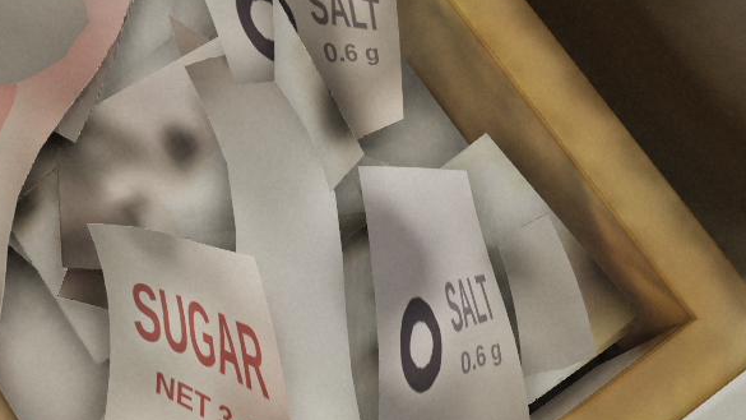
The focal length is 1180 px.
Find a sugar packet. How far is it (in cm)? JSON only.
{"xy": [186, 378], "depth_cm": 14.0}
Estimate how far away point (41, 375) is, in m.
0.16
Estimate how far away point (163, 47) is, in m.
0.16
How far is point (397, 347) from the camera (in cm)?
13.7
